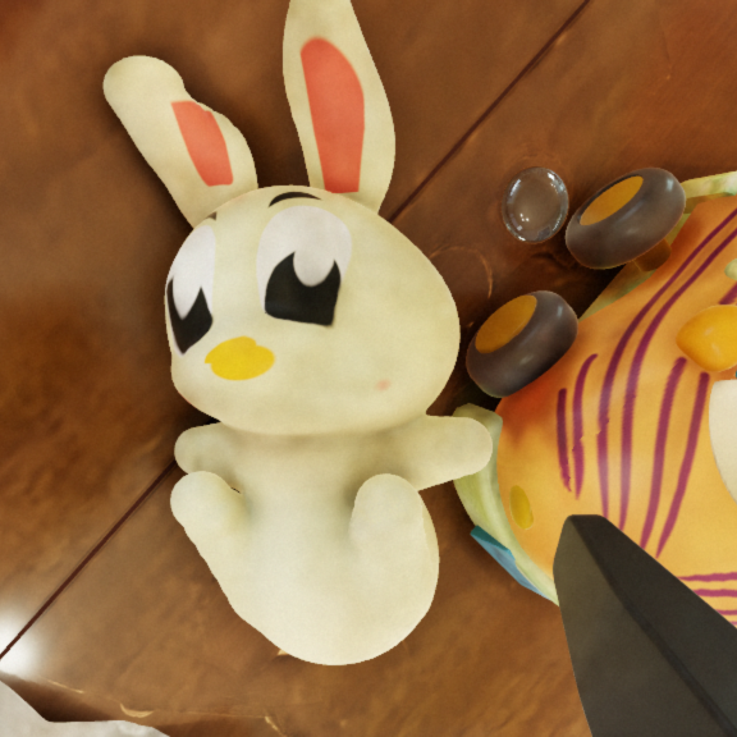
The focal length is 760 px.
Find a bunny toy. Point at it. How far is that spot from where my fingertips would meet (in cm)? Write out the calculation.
Where the fingertips would meet: pixel (258, 544), depth ≈ 9.4 cm
Bunny toy: pixel (347, 576), depth ≈ 14.6 cm
Forward = object depth - fingertip depth = 14.6 - 9.4 = 5.2 cm
Right of the fingertips ≈ 1.5 cm
Down from the fingertips ≈ 1.8 cm
Distance = √(forward² + right² + down²) = √(5.2² + 1.5² + 1.8²) = 5.7 cm
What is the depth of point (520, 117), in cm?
19.8
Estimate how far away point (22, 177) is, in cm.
16.5
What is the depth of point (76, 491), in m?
0.175
